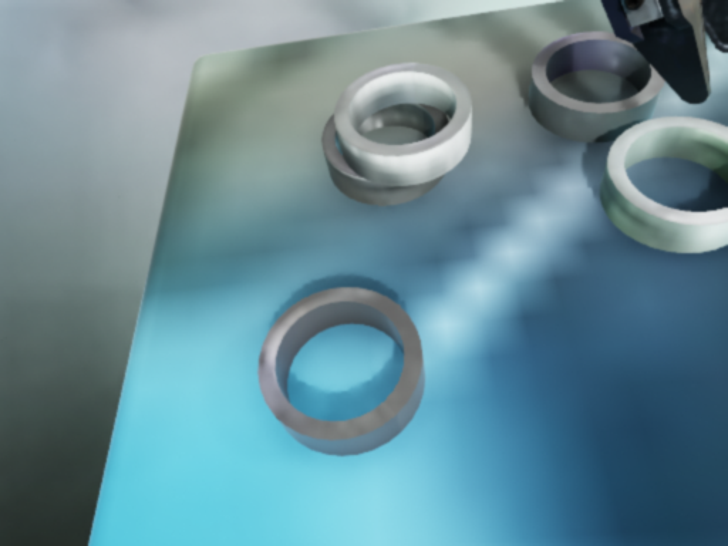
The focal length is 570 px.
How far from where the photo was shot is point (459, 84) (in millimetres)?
222

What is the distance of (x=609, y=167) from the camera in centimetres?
20.8

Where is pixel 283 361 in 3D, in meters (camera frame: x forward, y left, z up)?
(0.192, 0.027, -0.030)

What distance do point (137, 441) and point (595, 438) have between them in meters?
0.147

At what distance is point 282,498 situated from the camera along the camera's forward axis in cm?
17.5

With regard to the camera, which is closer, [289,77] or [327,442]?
[327,442]

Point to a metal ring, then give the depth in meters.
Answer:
(614,202), 0.207 meters

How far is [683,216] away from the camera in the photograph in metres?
0.192

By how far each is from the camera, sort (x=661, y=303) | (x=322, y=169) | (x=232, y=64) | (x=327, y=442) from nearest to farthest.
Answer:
(x=327, y=442)
(x=661, y=303)
(x=322, y=169)
(x=232, y=64)

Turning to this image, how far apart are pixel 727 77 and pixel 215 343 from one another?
0.241 m

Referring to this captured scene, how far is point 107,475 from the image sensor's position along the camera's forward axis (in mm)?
190

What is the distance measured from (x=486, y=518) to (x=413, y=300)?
7.6cm

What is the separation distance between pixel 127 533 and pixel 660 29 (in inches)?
8.69

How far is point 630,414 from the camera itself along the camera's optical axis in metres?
0.175

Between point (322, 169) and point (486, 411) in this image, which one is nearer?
point (486, 411)

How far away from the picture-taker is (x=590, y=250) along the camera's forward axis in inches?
8.22

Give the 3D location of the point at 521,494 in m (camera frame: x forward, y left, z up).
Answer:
(0.166, -0.046, -0.064)

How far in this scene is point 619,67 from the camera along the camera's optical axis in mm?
254
